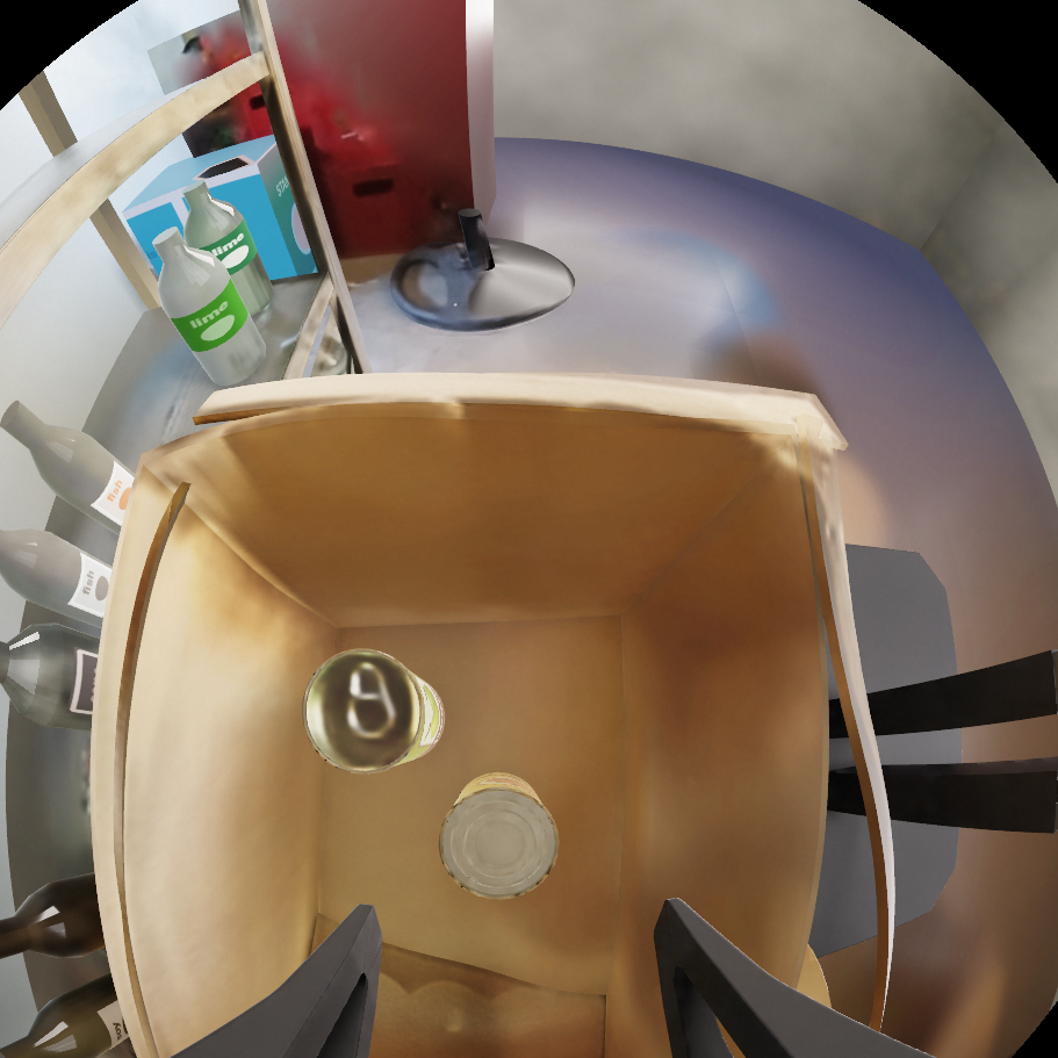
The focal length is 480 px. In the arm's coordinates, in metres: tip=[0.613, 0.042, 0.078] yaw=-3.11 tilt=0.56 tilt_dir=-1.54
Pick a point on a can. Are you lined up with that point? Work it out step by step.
Can: at (491, 842)
Spot straight below the gripper: (507, 823)
Error right in the picture ≈ -0.007 m
Error up in the picture ≈ -0.010 m
Picture right, in the arm's axes = (cos(yaw), sin(yaw)) = (cos(-3.11), sin(-3.11)) = (-1.000, -0.032)
Picture up, in the arm's axes = (-sin(yaw), cos(yaw)) = (0.032, -1.000)
Move = error right · picture right + error up · picture up = -0.007 · (-1.000, -0.032) + (-0.010) · (0.032, -1.000) = (0.007, 0.010) m
Target = tip + move = (0.613, 0.042) + (0.007, 0.010) = (0.620, 0.052) m
Length of the move = √(0.007² + 0.010²) = 0.012 m
Lined up (within 0.02 m)? 0.012 < 0.02, so yes
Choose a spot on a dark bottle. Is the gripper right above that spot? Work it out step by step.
Dark bottle: at (67, 914)
Spot straight below the gripper: (507, 823)
Error right in the picture ≈ -0.287 m
Error up in the picture ≈ -0.113 m
Picture right, in the arm's axes = (cos(yaw), sin(yaw)) = (cos(-3.11), sin(-3.11)) = (-1.000, -0.032)
Picture up, in the arm's axes = (-sin(yaw), cos(yaw)) = (0.032, -1.000)
Move = error right · picture right + error up · picture up = -0.287 · (-1.000, -0.032) + (-0.113) · (0.032, -1.000) = (0.283, 0.122) m
Target = tip + move = (0.613, 0.042) + (0.283, 0.122) = (0.896, 0.164) m
Length of the move = √(0.283² + 0.122²) = 0.308 m
Lined up (within 0.02 m)? 0.308 ≥ 0.02, so no
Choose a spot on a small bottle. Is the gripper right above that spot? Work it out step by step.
Small bottle: at (83, 597)
Spot straight below the gripper: (507, 823)
Error right in the picture ≈ -0.342 m
Error up in the picture ≈ 0.120 m
Picture right, in the arm's axes = (cos(yaw), sin(yaw)) = (cos(-3.11), sin(-3.11)) = (-1.000, -0.032)
Picture up, in the arm's axes = (-sin(yaw), cos(yaw)) = (0.032, -1.000)
Move = error right · picture right + error up · picture up = -0.342 · (-1.000, -0.032) + 0.120 · (0.032, -1.000) = (0.346, -0.109) m
Target = tip + move = (0.613, 0.042) + (0.346, -0.109) = (0.959, -0.067) m
Length of the move = √(0.346² + (-0.109)²) = 0.363 m
Lined up (within 0.02 m)? 0.363 ≥ 0.02, so no
